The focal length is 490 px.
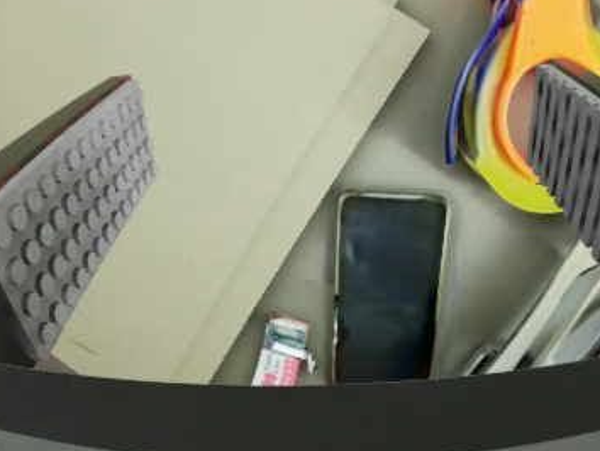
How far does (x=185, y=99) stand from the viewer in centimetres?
32.5

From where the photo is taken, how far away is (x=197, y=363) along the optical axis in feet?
1.277

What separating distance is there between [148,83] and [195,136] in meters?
0.052

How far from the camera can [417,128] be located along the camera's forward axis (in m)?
0.319

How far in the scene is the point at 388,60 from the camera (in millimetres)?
300

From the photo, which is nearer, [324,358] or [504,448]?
[504,448]

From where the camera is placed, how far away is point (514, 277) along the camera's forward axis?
34.0cm

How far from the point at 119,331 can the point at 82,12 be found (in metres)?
0.254

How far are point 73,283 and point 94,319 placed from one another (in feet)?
1.186

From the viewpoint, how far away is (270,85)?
31.4 centimetres

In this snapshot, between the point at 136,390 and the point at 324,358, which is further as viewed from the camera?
the point at 324,358

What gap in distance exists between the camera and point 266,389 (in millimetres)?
26

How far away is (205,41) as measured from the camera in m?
0.312

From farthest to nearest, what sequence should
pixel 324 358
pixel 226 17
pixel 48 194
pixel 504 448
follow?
pixel 324 358 > pixel 226 17 > pixel 48 194 > pixel 504 448

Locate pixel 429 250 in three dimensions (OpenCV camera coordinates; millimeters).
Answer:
(89, 18, 330)

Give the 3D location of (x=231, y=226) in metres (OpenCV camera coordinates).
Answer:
(-0.049, 0.001, 0.347)

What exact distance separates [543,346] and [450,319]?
85mm
